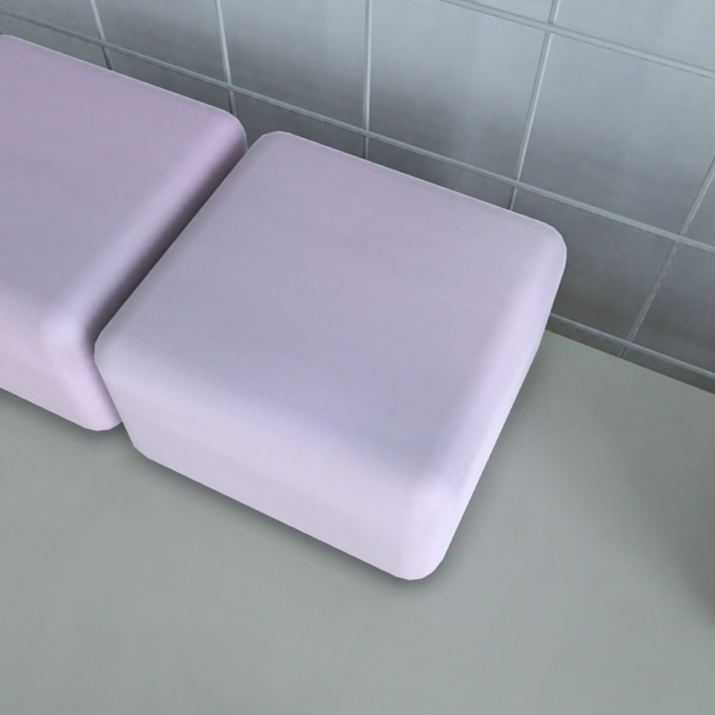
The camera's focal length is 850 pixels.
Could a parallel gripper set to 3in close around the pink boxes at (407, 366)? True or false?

false

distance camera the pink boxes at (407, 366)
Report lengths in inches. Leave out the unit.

10.1

